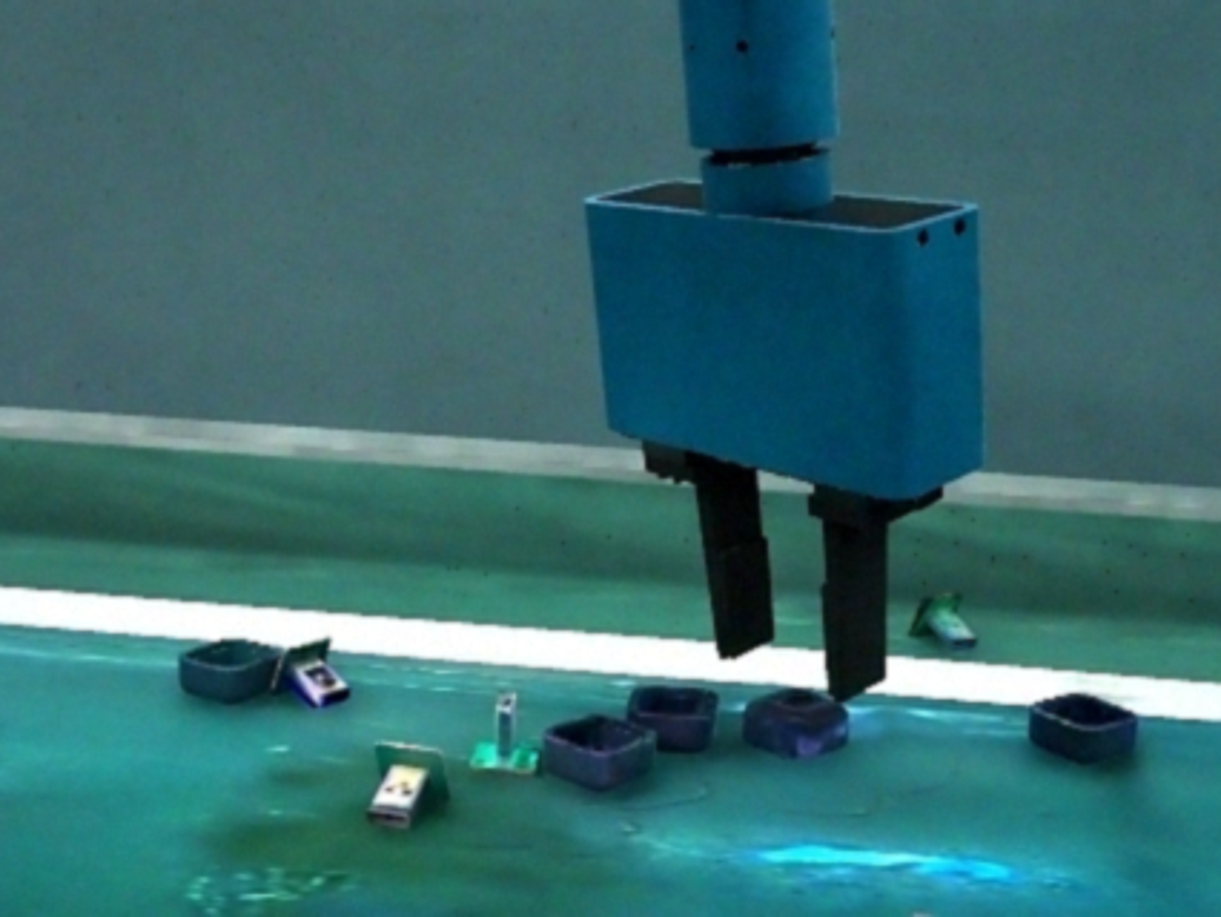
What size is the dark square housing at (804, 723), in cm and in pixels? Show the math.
Actual span ≈ 3.7 cm
Edges: (743, 723), (847, 723)
Apparent span = 847 - 743 = 104 px
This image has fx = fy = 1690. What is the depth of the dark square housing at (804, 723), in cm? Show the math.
Distance from the camera = focal length · actual span / apparent span = 1690 · 3.7 / 104 = 60.1 cm
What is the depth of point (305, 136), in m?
1.068
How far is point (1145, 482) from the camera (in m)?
1.042
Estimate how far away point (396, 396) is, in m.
1.093
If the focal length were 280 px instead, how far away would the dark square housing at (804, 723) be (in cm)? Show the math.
Distance from the camera = focal length · actual span / apparent span = 280 · 3.7 / 104 = 10.0 cm
